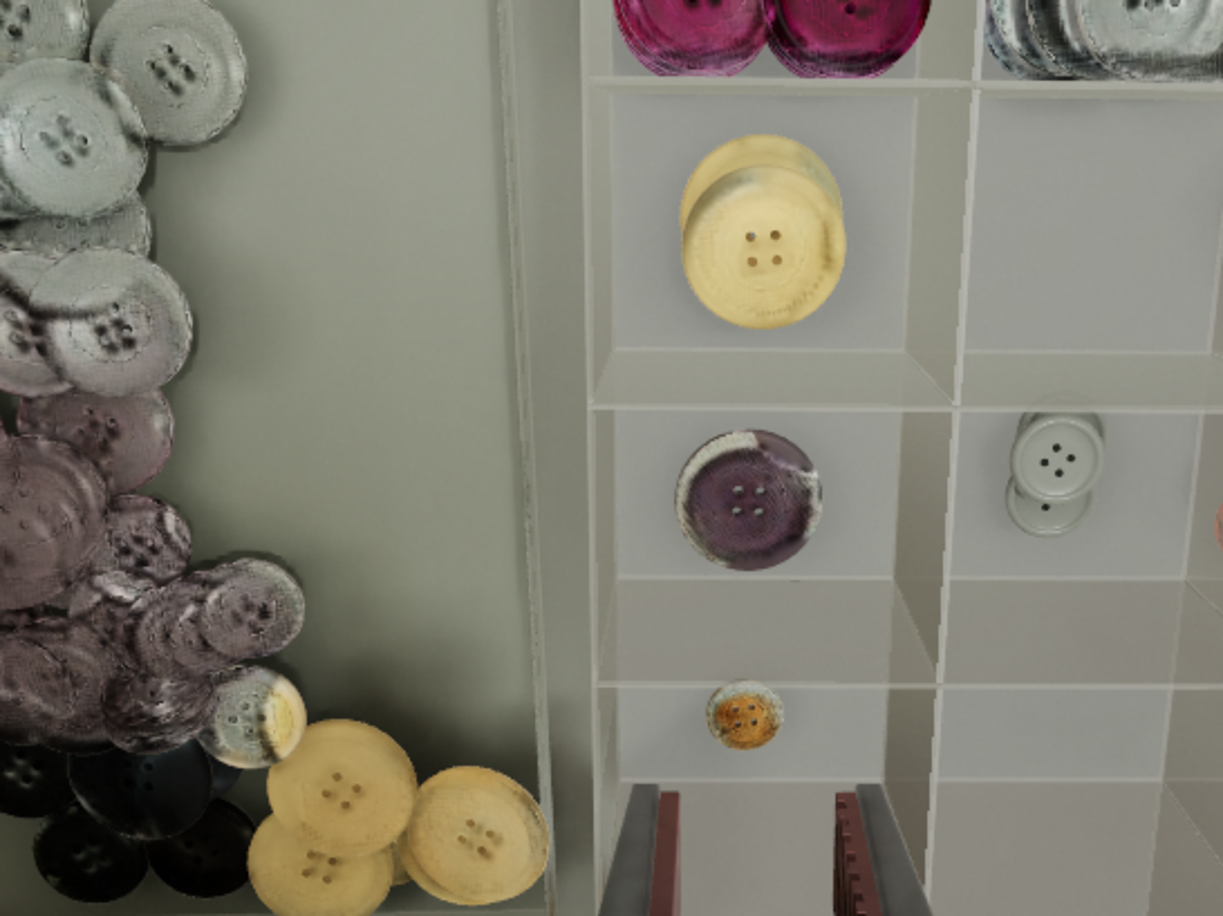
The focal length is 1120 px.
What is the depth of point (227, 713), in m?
0.215
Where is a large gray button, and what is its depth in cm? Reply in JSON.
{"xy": [146, 34], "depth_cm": 19.6}
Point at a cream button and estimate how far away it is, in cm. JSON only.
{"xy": [733, 209], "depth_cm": 20.1}
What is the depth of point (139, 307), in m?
0.197
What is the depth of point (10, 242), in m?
0.199
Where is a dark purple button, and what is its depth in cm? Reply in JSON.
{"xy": [697, 498], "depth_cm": 21.7}
